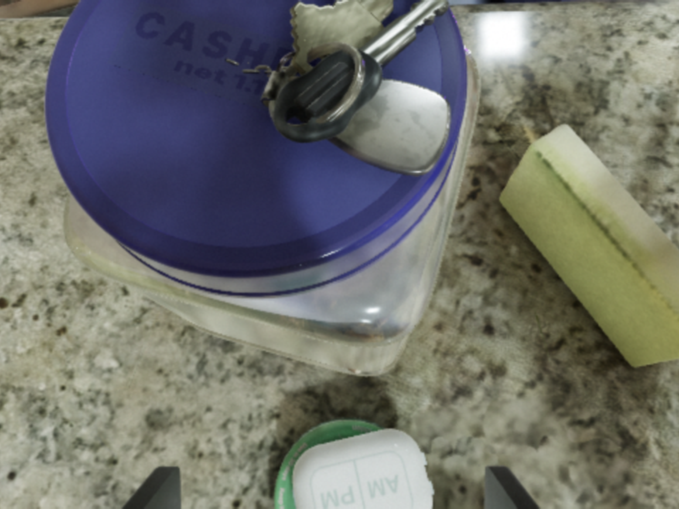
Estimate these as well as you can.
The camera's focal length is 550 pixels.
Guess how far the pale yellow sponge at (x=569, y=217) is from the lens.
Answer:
25.6 cm
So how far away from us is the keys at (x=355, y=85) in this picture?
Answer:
12.4 cm
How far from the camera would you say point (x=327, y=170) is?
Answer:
13.6 cm
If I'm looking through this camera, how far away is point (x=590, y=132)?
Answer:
32.6 cm
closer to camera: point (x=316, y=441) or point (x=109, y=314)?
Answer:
point (x=316, y=441)
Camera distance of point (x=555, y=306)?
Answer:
29.7 cm
